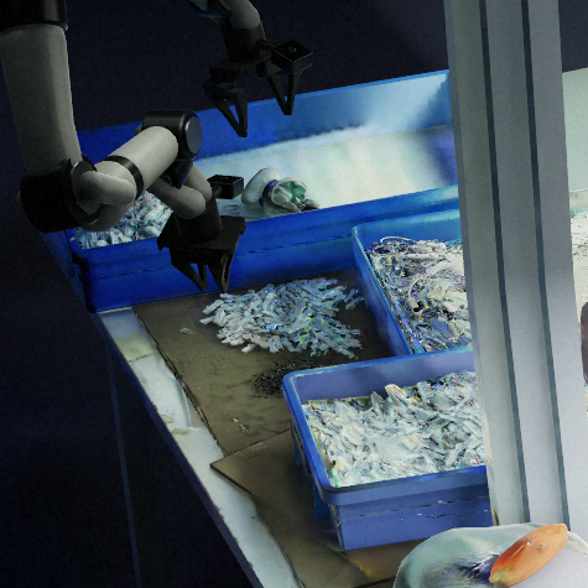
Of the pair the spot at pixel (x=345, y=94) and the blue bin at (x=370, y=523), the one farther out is the spot at pixel (x=345, y=94).
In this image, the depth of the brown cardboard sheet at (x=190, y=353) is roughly 4.11 m.
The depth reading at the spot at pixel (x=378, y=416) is 3.81 m.
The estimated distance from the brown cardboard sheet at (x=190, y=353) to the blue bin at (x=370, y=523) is 0.57 m.
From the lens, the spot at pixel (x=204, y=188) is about 4.06 m away.
